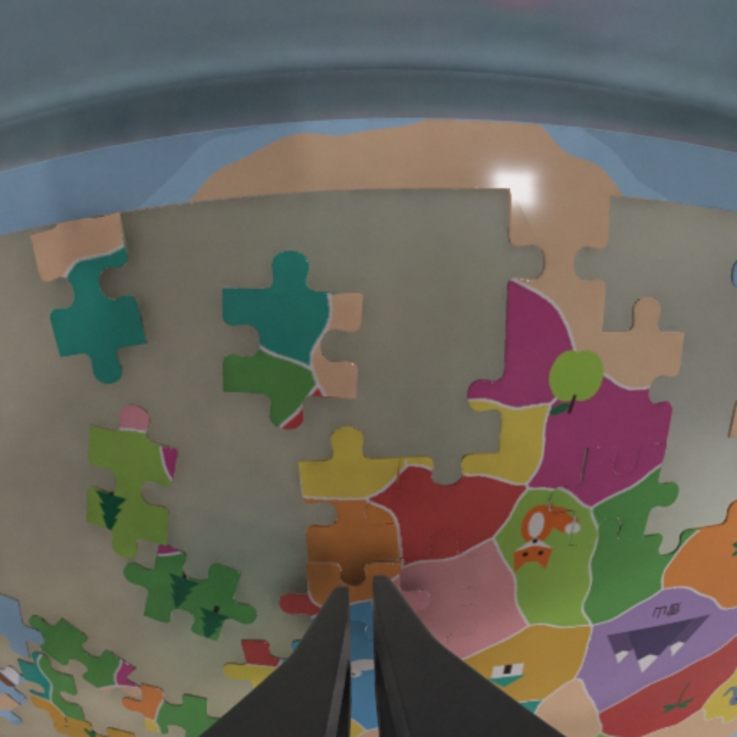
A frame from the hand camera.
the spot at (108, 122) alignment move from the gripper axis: left 4.8 centimetres; up 9.9 centimetres
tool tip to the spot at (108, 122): 11.1 centimetres
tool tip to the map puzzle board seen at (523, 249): 8.0 centimetres
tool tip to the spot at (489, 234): 7.9 centimetres
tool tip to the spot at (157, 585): 5.4 centimetres
